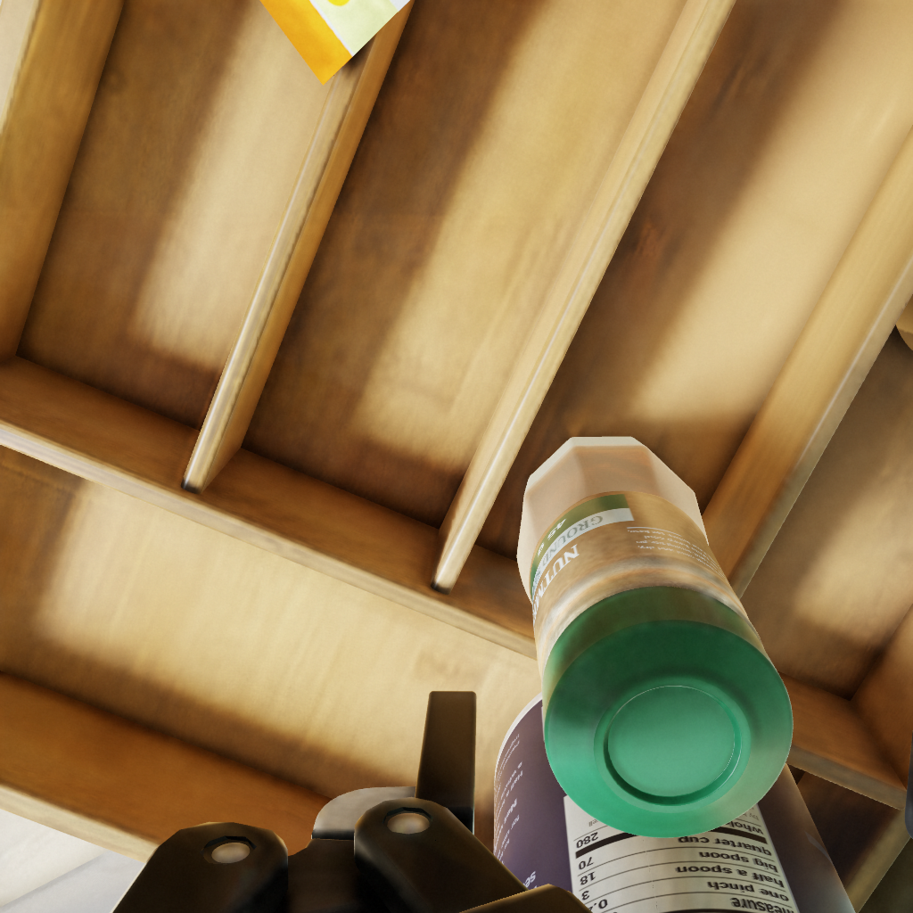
- What is the depth value of pixel (656,618)?
(a) 166 millimeters
(b) 86 millimeters
(c) 615 millimeters
(d) 320 millimeters
- (a)
- how much the gripper must go left-right, up-down and front-back for touching pixel (744,161)?
(a) 32 millimeters right, 100 millimeters up and 109 millimeters forward
(b) 32 millimeters left, 100 millimeters down and 109 millimeters forward
(c) 32 millimeters right, 100 millimeters down and 109 millimeters forward
(d) 32 millimeters left, 100 millimeters up and 109 millimeters forward
- (a)
- How deep is pixel (516,615) relative to the fingertips, in the gripper's pointing direction?
(a) 130 millimeters
(b) 41 millimeters
(c) 88 millimeters
(d) 60 millimeters
- (c)
- With depth held fixed, what translation aligns the gripper with pixel (656,618)? (Unit: millimeters)
- 4 millimeters left and 18 millimeters up
- Is pixel (516,615) sitting left or right of the fingertips?
(a) left
(b) right
- (a)
